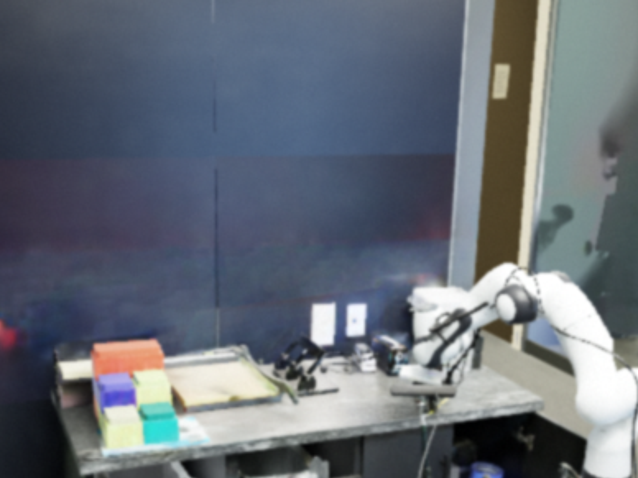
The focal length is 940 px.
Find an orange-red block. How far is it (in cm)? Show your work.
Location: (140, 352)
Endpoints: (92, 362), (164, 355)
Span in pixels = √((164 - 92)² + (362 - 355)²) = 72 px
Real span ≈ 20.3 cm
Depth = focal length × real span / span in pixels = 940 × 20.3 / 72 = 265.0 cm
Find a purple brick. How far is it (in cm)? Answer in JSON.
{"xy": [112, 385], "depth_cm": 261.4}
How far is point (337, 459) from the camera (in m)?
2.99
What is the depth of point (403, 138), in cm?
325.2
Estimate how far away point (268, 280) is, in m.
3.21
